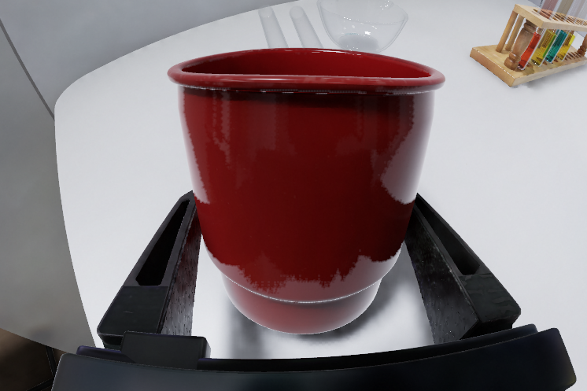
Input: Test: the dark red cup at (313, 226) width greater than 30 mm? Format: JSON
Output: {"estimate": true}
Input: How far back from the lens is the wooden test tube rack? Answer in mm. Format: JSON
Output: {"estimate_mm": 233}
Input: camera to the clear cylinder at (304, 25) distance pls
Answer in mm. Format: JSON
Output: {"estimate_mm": 254}
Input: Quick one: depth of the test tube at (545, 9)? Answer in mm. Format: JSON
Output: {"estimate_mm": 164}
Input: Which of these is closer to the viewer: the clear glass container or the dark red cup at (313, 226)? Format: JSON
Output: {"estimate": "dark red cup"}
